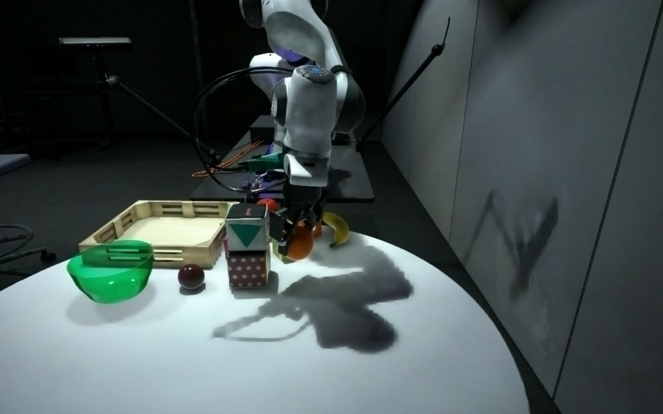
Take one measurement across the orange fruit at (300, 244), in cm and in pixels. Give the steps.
Actual span ≈ 6.6 cm
Edge pixels: (297, 259), (305, 227)
Span in the image = √((305 − 297)² + (259 − 227)²) = 33 px
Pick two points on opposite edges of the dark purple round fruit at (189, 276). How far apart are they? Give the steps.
Actual span ≈ 5.1 cm
Edge pixels: (178, 276), (204, 276)
Span in the image = 204 − 178 = 26 px
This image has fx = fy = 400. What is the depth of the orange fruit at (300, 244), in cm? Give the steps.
Depth = focal length × actual span ÷ span in the image = 400 × 6.6 ÷ 33 = 80.0 cm
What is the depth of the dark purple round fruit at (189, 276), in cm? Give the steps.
Depth = focal length × actual span ÷ span in the image = 400 × 5.1 ÷ 26 = 78.5 cm
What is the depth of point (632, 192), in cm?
107.3
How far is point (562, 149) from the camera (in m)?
1.375
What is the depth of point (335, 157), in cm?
175.9
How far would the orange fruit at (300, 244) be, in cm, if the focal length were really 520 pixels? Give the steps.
Depth = focal length × actual span ÷ span in the image = 520 × 6.6 ÷ 33 = 104.0 cm
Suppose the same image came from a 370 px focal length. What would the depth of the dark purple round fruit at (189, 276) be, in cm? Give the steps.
Depth = focal length × actual span ÷ span in the image = 370 × 5.1 ÷ 26 = 72.6 cm
